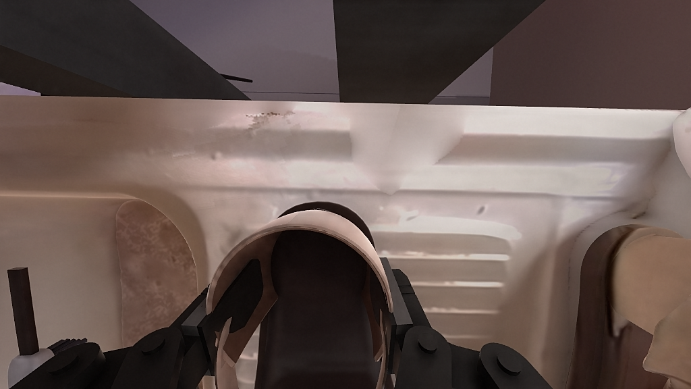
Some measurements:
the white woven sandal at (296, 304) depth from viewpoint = 12.5 cm.
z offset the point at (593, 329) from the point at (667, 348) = 5.3 cm.
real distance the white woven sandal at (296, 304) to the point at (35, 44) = 38.9 cm.
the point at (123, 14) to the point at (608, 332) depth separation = 18.3 cm.
